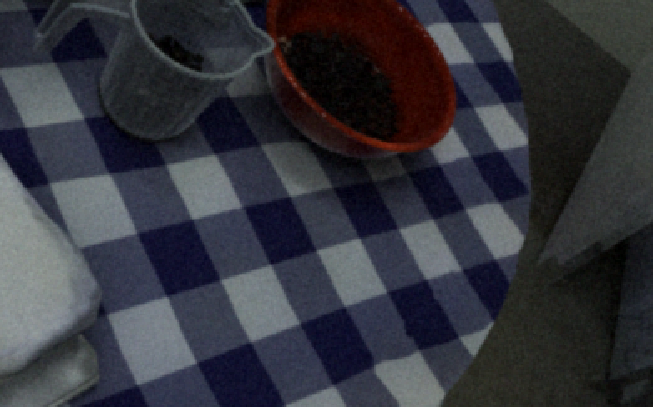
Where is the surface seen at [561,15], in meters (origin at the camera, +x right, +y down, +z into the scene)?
(0.653, -0.521, 2.577)

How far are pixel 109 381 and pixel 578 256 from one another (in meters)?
1.488

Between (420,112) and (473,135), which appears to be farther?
(473,135)

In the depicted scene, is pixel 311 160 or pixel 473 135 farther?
pixel 473 135

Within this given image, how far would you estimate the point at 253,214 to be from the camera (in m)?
0.615

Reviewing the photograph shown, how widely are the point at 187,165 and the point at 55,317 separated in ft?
0.567

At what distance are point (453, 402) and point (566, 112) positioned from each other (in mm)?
988

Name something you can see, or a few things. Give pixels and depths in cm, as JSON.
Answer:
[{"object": "red bowl", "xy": [428, 92], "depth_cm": 72.1}, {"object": "clear plastic cup", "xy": [129, 84], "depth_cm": 55.9}]

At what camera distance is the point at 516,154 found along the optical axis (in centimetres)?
80.9

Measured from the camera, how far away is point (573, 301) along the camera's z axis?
195.9cm

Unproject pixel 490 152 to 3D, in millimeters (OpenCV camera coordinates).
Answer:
(140, -44, 790)

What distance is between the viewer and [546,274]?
1.910m

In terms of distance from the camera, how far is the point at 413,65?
0.734m

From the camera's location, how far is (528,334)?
1.830 m

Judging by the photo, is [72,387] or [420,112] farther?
[420,112]

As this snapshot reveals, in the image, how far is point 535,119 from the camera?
223.9 cm

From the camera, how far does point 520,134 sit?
82.6cm

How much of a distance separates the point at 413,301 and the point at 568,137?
172.4 cm
